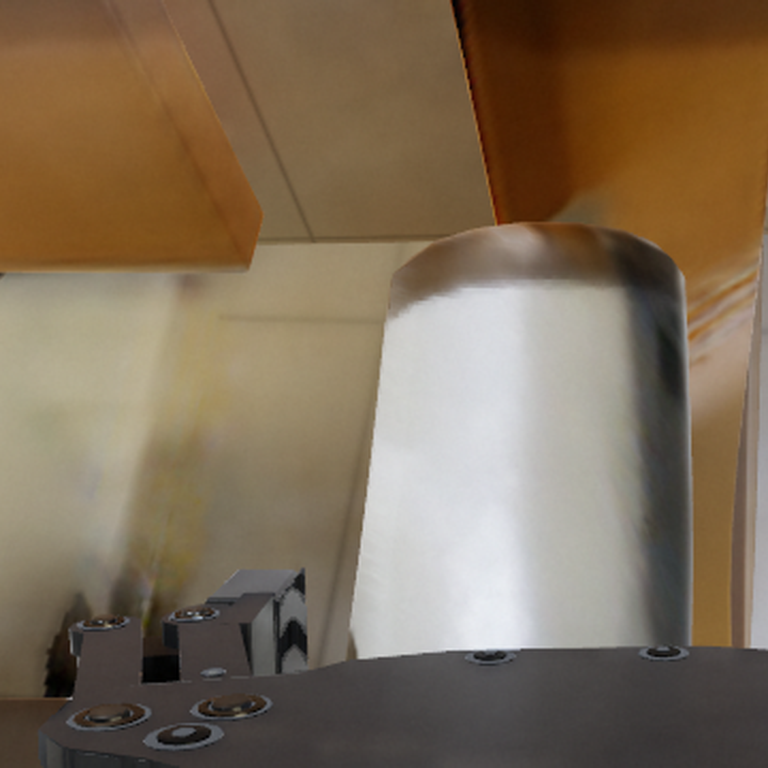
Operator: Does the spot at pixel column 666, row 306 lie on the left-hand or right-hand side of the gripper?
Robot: right
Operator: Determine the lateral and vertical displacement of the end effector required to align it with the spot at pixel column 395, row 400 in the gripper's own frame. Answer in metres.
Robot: left 0.026 and up 0.029
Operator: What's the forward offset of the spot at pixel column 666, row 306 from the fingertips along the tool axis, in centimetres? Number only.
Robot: 2.5
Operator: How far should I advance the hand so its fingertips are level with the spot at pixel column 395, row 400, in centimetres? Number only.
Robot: 1.9
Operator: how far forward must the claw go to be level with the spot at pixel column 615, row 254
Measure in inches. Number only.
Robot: 1.0
